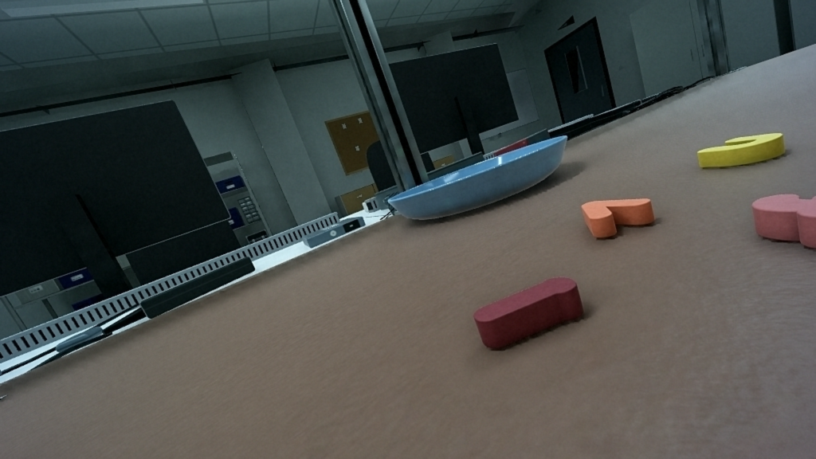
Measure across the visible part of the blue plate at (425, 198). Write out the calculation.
Real size ≈ 15.8 cm
Opposite edges: (400, 213), (563, 154)
Size in the image = sqrt((563 - 400)^2 + (213 - 154)^2) = 173 px
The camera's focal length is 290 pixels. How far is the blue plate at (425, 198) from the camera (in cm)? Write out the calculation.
Depth = focal length * real size / size in the image = 290 * 15.8 / 173 = 26.5 cm
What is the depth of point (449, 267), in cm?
14.3
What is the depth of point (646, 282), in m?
0.08
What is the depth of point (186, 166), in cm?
79.4
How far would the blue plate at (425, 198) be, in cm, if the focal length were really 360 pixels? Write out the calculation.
Depth = focal length * real size / size in the image = 360 * 15.8 / 173 = 32.9 cm
